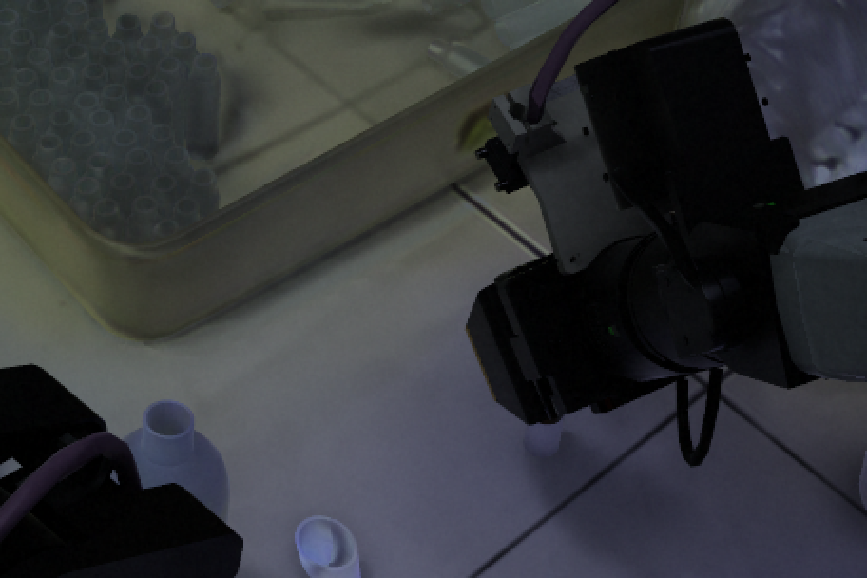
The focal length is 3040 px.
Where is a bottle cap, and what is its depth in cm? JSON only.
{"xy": [333, 548], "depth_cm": 132.3}
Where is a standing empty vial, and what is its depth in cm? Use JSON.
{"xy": [196, 122], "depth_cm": 143.6}
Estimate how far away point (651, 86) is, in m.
1.121
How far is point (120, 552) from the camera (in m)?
0.879
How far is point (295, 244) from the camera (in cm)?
140.2
